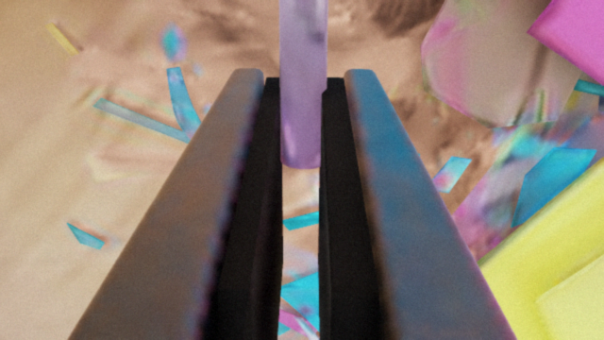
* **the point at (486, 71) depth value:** 161 millimeters
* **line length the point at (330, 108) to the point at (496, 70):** 96 millimeters
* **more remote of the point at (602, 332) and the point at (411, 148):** the point at (602, 332)
